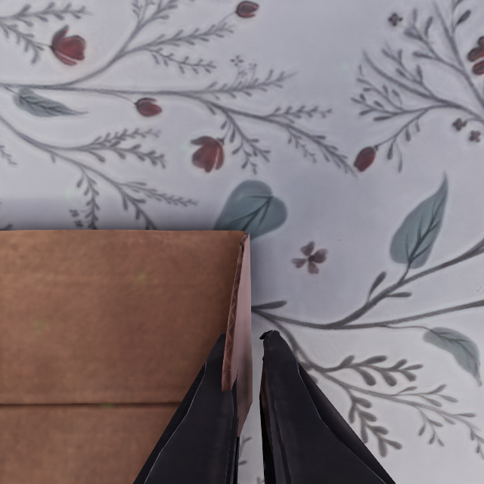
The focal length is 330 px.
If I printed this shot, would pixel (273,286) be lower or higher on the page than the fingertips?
higher
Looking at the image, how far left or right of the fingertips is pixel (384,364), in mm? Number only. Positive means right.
49
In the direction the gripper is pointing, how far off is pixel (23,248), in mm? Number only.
21
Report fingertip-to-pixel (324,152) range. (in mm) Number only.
68
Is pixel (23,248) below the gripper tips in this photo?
no
